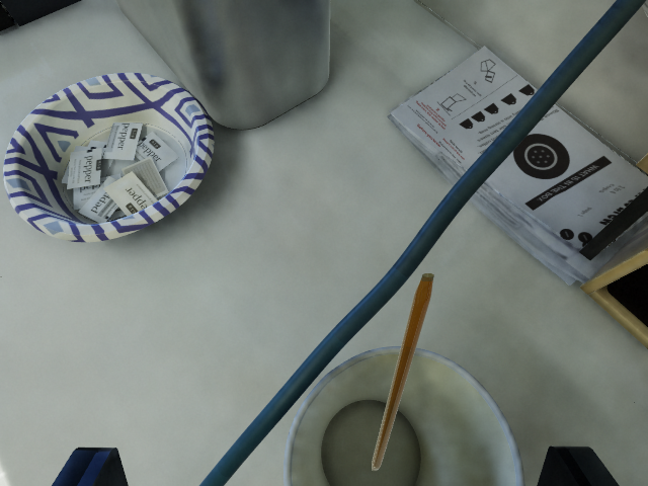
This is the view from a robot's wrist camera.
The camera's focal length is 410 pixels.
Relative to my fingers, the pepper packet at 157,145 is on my left.
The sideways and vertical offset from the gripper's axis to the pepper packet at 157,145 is 5.6 inches to the left and 0.7 inches up.
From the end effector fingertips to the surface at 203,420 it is 7.7 inches.
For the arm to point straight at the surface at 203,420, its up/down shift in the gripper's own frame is 5.1 inches down.
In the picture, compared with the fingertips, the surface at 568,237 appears higher.
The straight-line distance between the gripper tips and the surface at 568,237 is 10.9 inches.
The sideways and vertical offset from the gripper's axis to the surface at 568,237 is 7.0 inches to the right and 1.5 inches down.
